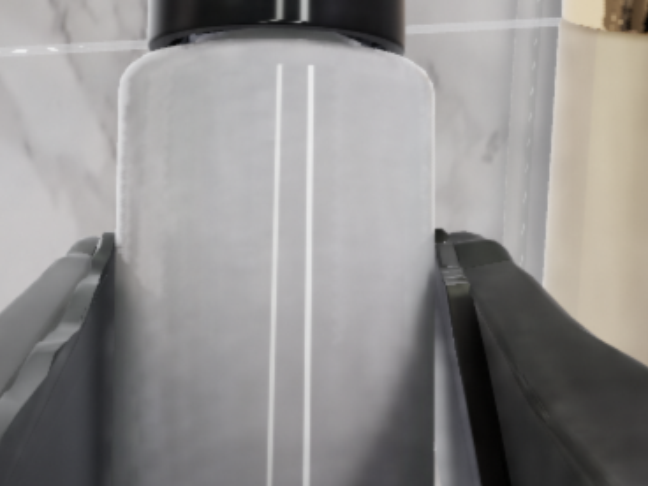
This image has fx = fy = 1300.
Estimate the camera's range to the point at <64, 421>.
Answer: 11.4 cm.
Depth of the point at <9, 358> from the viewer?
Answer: 10.9 cm.
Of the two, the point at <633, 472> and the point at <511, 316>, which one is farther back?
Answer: The point at <511, 316>.
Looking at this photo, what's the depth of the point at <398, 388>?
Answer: 12.8 cm.
